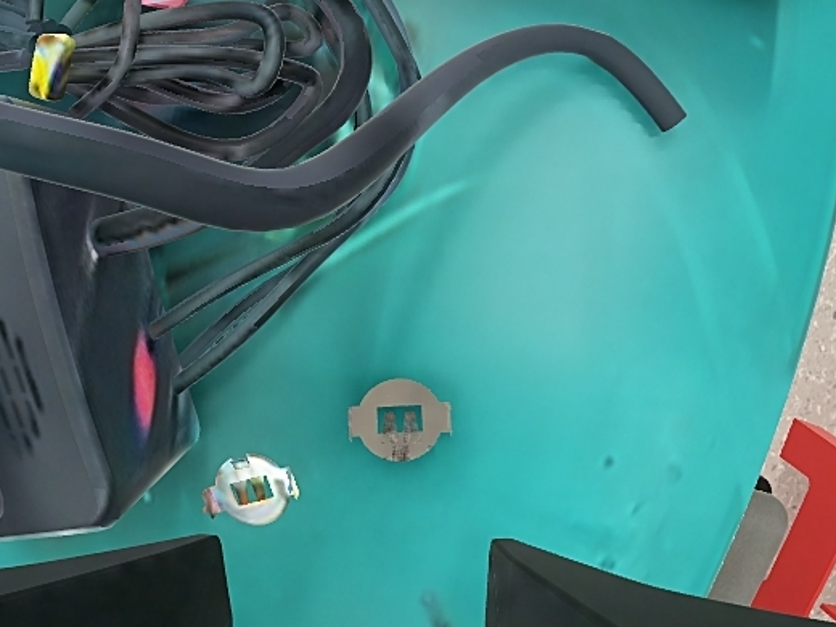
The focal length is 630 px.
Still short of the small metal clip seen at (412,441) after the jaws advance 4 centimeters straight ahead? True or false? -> True
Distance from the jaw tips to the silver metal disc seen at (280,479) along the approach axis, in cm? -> About 6.3 centimeters.
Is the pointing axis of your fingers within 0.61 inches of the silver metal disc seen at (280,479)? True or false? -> False
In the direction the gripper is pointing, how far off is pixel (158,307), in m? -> 0.058 meters.
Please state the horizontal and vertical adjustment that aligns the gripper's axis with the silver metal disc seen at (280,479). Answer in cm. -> You'd move 2.3 centimeters left and 1.3 centimeters down.
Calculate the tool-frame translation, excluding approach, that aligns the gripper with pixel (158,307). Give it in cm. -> It's 4.7 centimeters left and 2.7 centimeters up.
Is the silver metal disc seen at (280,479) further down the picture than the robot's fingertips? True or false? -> False.
